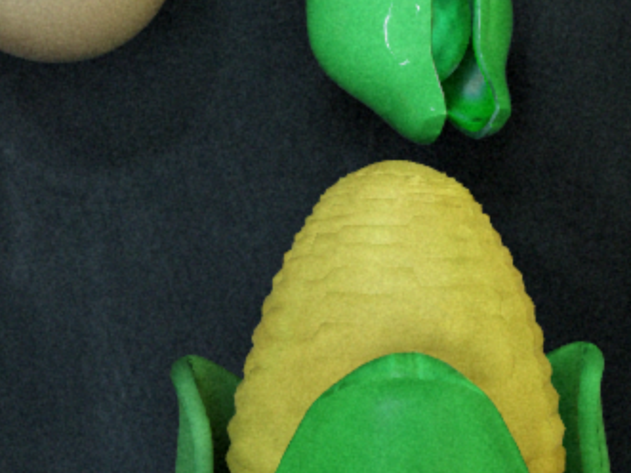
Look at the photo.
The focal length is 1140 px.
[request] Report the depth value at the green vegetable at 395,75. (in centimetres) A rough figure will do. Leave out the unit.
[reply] 18
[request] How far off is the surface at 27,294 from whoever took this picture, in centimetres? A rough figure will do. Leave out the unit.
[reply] 21
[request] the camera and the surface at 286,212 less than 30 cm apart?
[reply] yep
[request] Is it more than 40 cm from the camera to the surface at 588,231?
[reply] nope
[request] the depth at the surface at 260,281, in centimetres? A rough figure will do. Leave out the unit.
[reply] 21
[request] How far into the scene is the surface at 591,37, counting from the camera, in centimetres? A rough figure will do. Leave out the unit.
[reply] 21
